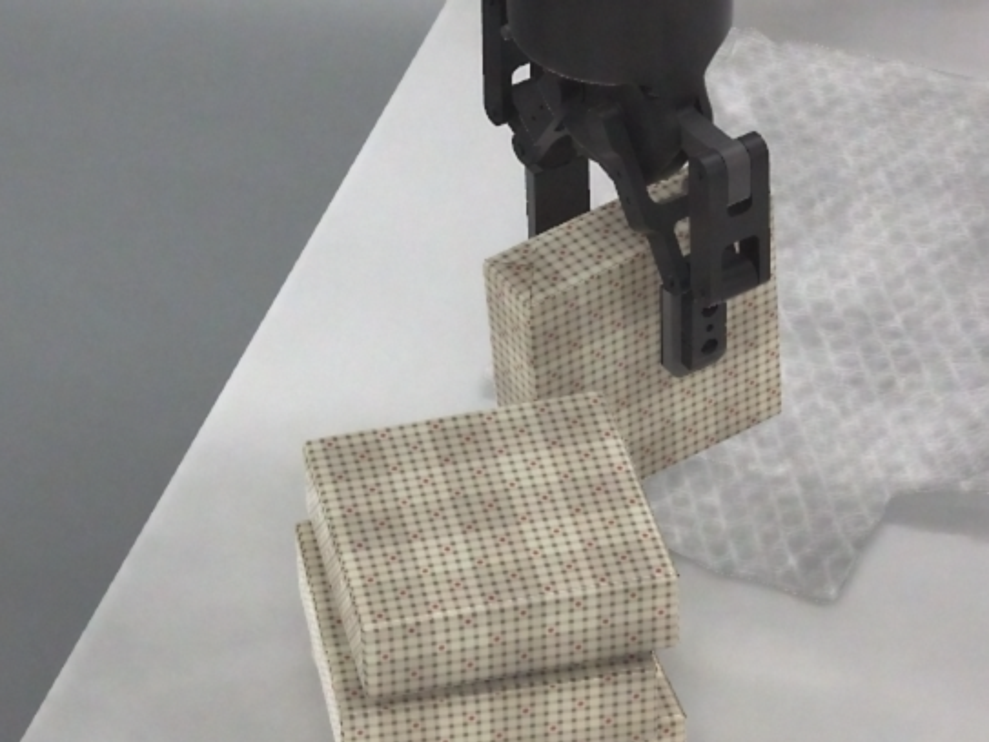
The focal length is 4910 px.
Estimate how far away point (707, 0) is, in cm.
159.6
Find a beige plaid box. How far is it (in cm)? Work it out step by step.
Position in the image: (547, 575)
Opposite edges: (327, 572), (653, 514)
Span in the image = sqrt((653 - 327)**2 + (572 - 514)**2) = 331 px
Actual span ~ 10.7 cm
Distance = focal length * actual span / span in the image = 4910 * 10.7 / 331 = 158.7 cm
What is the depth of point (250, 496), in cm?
175.6
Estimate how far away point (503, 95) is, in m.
1.704
